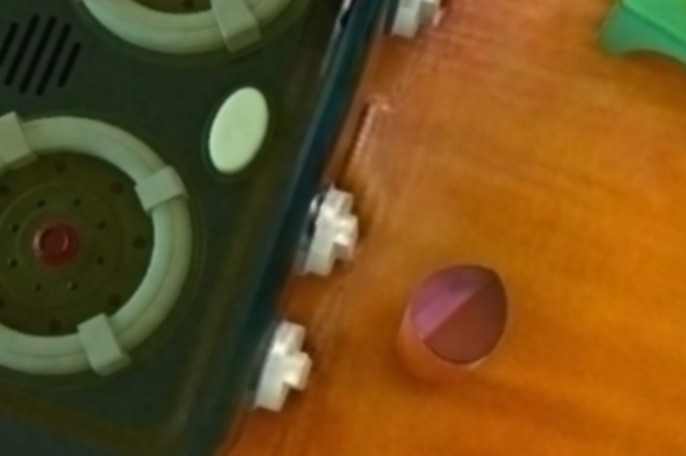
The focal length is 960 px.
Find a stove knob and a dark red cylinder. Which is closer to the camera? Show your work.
Stove knob: pixel (297, 369), depth ≈ 30.2 cm
Dark red cylinder: pixel (476, 305), depth ≈ 26.1 cm
Comparison: 26.1 < 30.2
Closer: dark red cylinder
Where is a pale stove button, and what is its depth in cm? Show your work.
Location: (245, 114)
Edges: (219, 170), (259, 90)
Size in pixels = √((259 - 219)² + (170 - 90)²) = 89 px
True size ≈ 2.9 cm
Distance from the camera = focal length · true size / size in pixels = 960 · 2.9 / 89 = 31.3 cm
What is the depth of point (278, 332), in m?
0.307
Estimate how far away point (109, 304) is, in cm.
29.6
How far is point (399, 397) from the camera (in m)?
0.331
